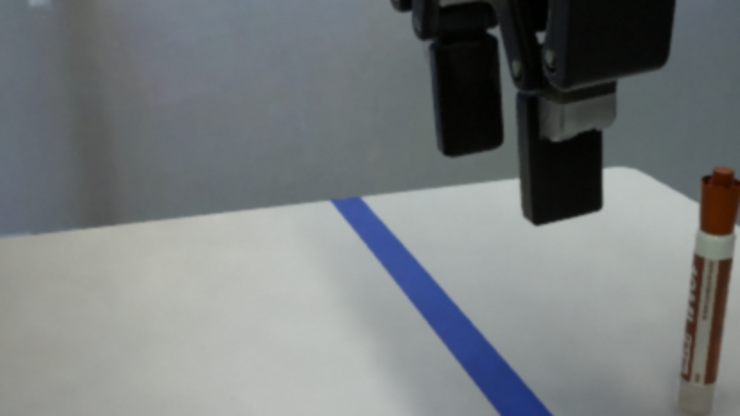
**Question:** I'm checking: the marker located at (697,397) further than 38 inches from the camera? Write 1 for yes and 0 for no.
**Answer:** 0

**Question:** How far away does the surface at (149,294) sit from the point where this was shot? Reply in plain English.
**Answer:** Looks like 24.0 inches.

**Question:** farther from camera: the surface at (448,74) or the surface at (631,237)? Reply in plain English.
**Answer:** Farther: the surface at (631,237)

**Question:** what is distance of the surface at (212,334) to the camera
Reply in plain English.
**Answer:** It's 22.0 inches away.

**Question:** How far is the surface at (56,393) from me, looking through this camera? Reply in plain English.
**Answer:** Roughly 19.7 inches.

